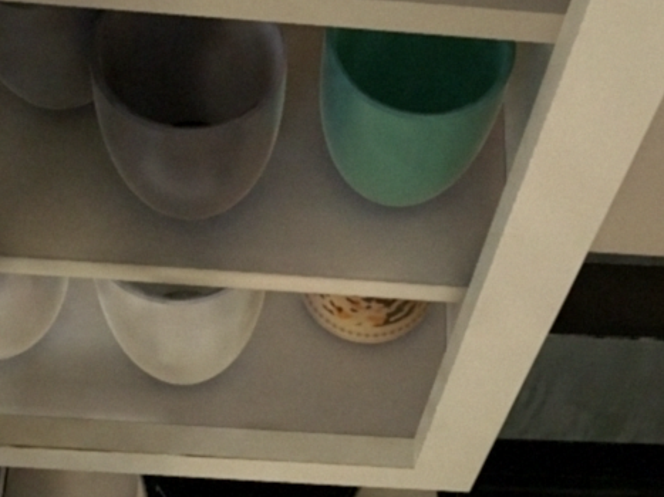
Out of the spot at pixel (x=549, y=95) and the spot at pixel (x=647, y=243), which is closer in?
Answer: spot at pixel (x=549, y=95)
Out of the spot at pixel (x=114, y=156) and the spot at pixel (x=44, y=283), which is closer in?
Answer: spot at pixel (x=114, y=156)
Out of the spot at pixel (x=39, y=39) and the spot at pixel (x=246, y=465), which is closer in?
Answer: spot at pixel (x=39, y=39)
Depth of the spot at pixel (x=587, y=429) from the viewer? Answer in mm. Digits only.
Answer: 1314
